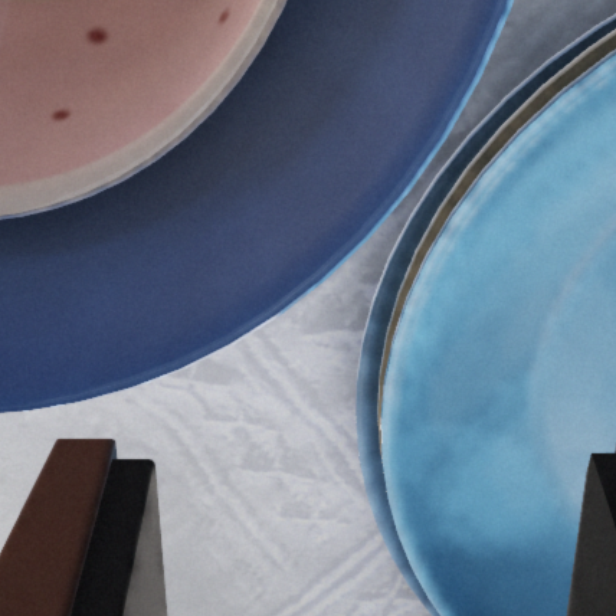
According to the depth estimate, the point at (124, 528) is 68 millimeters from the camera.
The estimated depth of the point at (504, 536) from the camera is 240 millimeters.
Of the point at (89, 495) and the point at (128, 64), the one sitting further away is the point at (128, 64).
